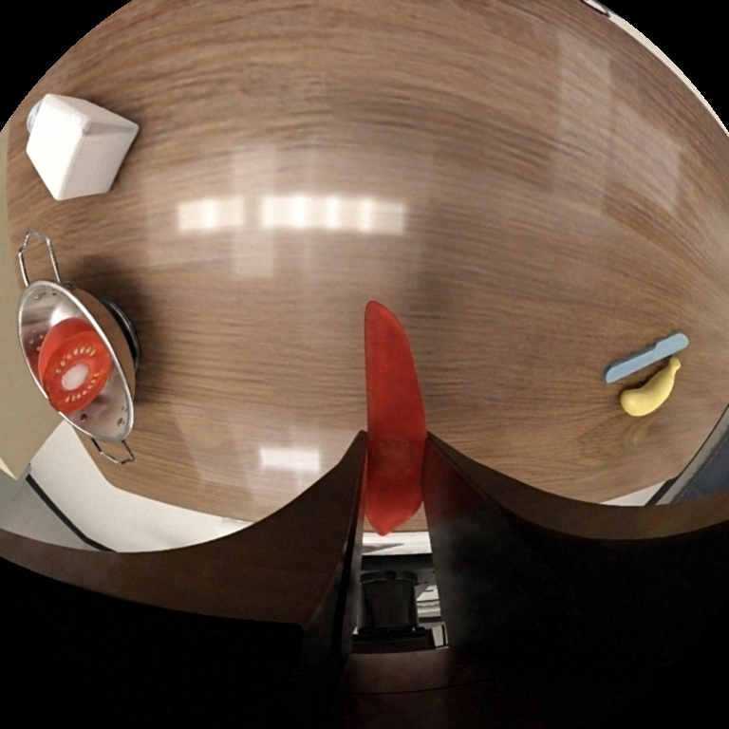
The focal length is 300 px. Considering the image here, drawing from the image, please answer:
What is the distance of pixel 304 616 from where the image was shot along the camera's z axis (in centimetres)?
1.3

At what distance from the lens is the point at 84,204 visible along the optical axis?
0.291 ft

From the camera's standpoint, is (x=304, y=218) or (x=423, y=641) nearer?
(x=304, y=218)

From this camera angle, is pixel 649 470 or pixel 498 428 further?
pixel 649 470

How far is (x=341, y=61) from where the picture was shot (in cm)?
7.1

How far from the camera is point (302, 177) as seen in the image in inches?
3.84

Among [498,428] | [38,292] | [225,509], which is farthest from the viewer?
[225,509]

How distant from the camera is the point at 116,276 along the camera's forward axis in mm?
112

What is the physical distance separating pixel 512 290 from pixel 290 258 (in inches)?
3.89

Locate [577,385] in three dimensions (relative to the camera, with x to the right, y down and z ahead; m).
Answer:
(0.133, 0.013, 0.153)

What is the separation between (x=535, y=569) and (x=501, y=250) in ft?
0.392

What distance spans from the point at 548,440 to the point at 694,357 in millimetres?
173

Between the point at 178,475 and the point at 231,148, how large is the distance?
8.76 inches

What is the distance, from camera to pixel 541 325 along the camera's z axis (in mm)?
132

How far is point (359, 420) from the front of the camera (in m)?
0.160

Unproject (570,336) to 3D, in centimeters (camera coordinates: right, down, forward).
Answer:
(11.2, -1.5, 13.5)

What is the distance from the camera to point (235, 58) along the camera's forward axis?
6.6 cm
